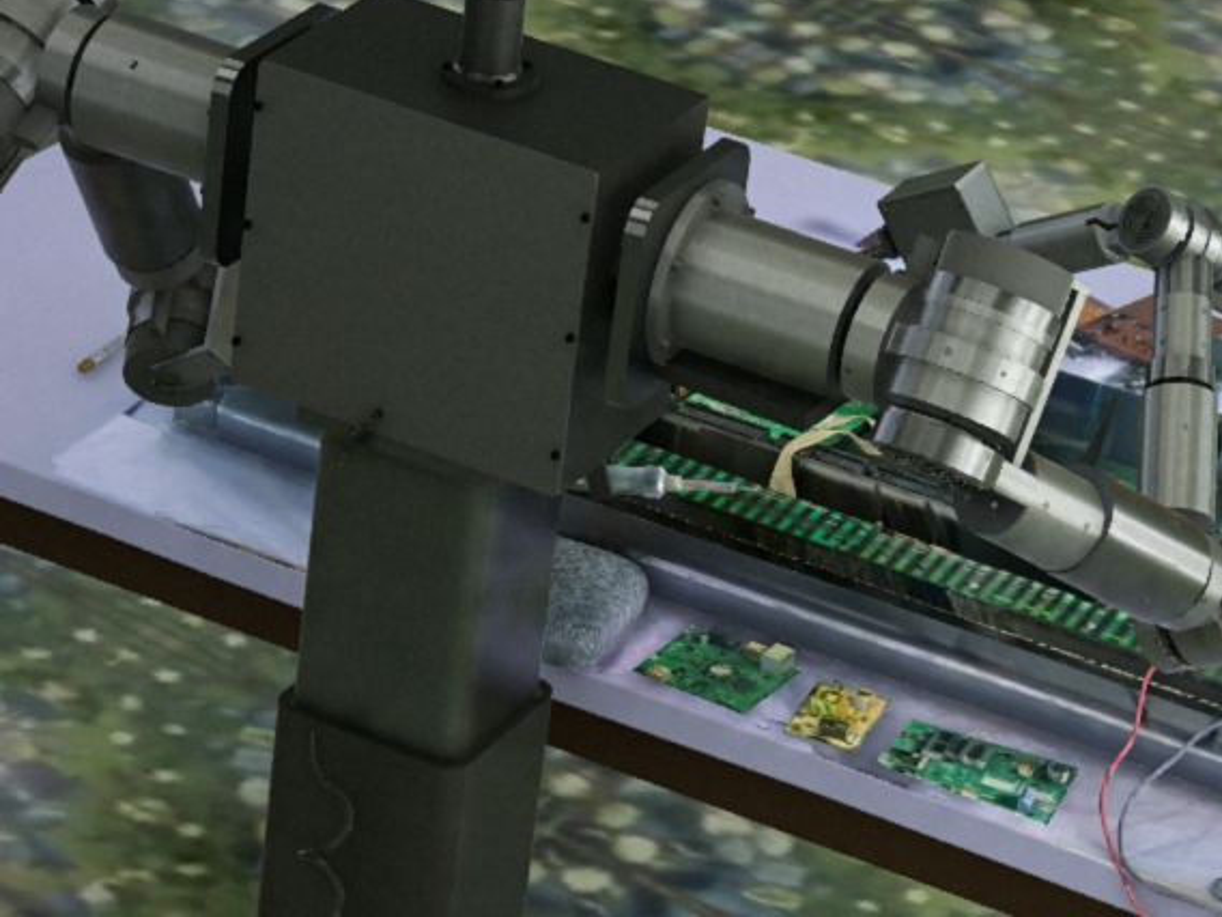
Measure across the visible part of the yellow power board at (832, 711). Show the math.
Physical size ≈ 5.9 cm
Endpoints: (800, 703), (873, 723)
Size in the image = sqrt((873 - 800)^2 + (723 - 703)^2) = 76 px
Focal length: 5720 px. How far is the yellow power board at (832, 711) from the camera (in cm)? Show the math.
Distance = focal length * physical size / size in the image = 5720 * 5.9 / 76 = 444.1 cm
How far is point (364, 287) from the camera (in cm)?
404.1
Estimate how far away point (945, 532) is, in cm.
463.3
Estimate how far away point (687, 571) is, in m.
4.552
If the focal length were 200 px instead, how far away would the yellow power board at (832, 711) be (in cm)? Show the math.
Distance = focal length * physical size / size in the image = 200 * 5.9 / 76 = 15.5 cm
